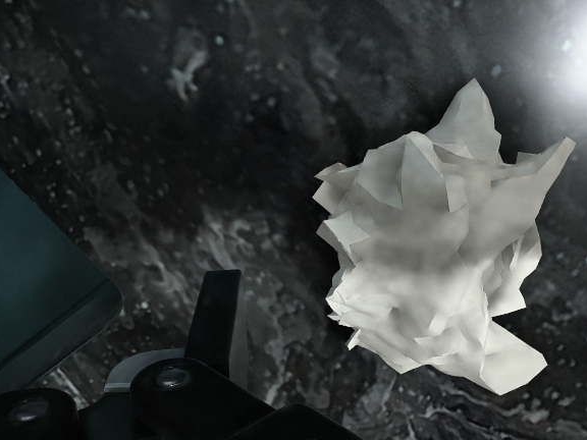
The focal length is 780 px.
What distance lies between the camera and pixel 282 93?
19.6cm

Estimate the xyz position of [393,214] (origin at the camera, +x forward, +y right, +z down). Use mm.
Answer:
(167, 22, -1)

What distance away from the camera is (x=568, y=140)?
0.18 meters

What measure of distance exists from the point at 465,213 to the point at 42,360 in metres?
0.14

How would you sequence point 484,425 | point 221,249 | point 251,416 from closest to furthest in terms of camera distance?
1. point 251,416
2. point 221,249
3. point 484,425

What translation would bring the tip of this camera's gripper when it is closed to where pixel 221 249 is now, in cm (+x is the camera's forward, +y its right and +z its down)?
(4.3, -5.2, -0.4)

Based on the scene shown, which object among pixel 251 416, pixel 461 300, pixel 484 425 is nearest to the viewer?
pixel 251 416

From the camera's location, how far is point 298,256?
0.696 ft

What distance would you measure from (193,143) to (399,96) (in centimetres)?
5.4

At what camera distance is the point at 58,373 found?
0.23 meters

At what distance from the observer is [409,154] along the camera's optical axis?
15.8cm

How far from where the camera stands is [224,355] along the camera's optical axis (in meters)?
0.12

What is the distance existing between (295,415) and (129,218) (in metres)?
0.12

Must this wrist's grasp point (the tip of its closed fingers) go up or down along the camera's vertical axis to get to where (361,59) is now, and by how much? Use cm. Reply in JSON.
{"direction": "up", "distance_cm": 5.2}

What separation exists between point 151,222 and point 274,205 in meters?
0.03

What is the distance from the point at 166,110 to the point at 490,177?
0.268 ft

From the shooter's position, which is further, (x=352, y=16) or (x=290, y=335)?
(x=290, y=335)

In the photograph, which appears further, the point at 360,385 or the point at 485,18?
the point at 360,385

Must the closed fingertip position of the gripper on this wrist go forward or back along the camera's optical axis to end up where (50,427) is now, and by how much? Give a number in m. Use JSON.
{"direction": "back", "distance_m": 0.068}

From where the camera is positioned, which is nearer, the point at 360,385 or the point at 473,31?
the point at 473,31

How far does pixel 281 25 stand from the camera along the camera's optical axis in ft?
0.62

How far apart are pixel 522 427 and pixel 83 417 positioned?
0.16 meters

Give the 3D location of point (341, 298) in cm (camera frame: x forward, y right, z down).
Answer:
(18.8, 1.2, 1.9)

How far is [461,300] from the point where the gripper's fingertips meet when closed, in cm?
1.5

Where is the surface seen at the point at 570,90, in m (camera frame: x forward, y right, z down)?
(0.196, 0.070, -0.033)

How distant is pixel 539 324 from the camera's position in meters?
0.22

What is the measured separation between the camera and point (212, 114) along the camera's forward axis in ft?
0.65
